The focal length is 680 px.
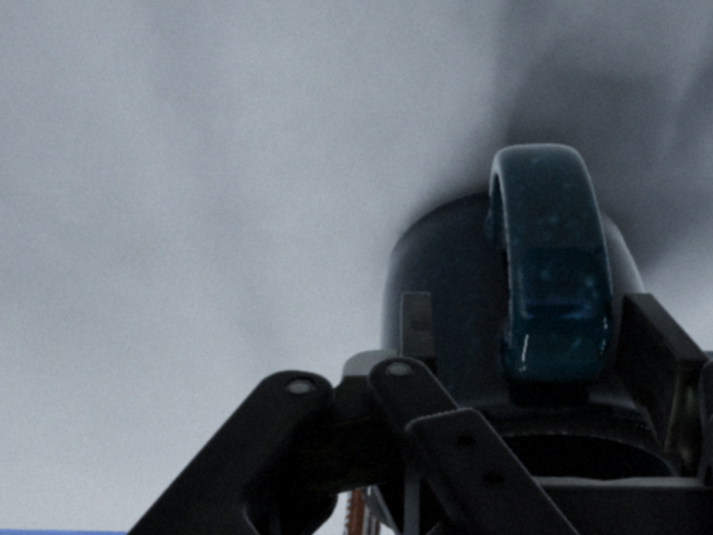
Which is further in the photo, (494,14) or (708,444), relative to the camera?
(494,14)

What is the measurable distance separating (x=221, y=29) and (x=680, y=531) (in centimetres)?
16.8

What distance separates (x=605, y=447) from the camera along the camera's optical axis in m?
0.240

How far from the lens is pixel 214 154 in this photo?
22.8cm

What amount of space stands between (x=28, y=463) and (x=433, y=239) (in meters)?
0.323

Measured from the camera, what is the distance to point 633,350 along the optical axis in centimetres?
15.7

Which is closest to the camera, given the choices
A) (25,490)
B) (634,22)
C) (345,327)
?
(634,22)

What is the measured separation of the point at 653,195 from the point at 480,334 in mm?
89

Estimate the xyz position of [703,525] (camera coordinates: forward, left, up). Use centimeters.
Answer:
(8.9, -4.7, -3.5)

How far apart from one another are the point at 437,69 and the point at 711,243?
0.127 metres

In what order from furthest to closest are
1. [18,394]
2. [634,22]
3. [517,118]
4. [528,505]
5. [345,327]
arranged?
[18,394] → [345,327] → [517,118] → [634,22] → [528,505]

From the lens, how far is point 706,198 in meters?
0.231

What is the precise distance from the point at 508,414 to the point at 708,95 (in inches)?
4.55

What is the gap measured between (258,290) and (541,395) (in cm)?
14.2

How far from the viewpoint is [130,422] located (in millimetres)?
372

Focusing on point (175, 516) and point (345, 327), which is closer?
point (175, 516)

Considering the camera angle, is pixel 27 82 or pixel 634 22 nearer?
pixel 634 22

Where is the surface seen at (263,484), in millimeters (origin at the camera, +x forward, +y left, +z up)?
(102, 14, -33)

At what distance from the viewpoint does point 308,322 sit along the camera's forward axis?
0.296 m

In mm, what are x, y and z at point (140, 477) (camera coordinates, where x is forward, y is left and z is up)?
(427, 136, -133)

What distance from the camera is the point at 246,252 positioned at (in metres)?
0.264

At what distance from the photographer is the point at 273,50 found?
0.652ft

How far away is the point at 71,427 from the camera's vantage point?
38.0cm
